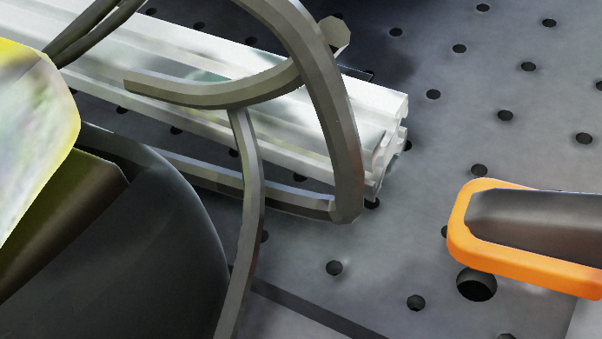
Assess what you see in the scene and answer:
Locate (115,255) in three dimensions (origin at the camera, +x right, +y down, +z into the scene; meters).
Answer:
(-0.041, 0.019, 0.138)

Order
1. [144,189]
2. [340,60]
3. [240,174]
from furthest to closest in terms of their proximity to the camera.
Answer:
[340,60], [240,174], [144,189]

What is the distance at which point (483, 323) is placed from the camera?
0.167 metres

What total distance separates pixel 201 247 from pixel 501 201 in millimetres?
82

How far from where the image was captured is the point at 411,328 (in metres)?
0.169

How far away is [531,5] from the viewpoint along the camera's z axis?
0.243 m

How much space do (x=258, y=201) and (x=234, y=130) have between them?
0.023 meters

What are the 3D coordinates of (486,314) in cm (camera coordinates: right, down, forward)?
(5.0, 3.9, 16.9)

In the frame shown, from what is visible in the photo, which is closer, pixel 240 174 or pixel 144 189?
pixel 144 189

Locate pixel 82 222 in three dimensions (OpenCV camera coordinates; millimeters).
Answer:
(-51, 13, 146)

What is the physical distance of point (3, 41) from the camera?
131 millimetres

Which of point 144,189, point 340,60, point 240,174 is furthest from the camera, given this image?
point 340,60

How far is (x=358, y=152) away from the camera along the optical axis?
5.76 inches

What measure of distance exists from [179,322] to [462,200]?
8.7 cm

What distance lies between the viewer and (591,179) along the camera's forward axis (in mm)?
192

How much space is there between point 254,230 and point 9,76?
0.069 m

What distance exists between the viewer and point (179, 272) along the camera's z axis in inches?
5.80

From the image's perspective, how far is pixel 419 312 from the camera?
0.562 feet

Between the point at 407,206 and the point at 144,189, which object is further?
the point at 407,206

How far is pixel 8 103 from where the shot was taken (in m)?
0.121

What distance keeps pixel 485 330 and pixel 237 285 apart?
0.219 feet

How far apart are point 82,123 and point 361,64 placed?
0.342 feet
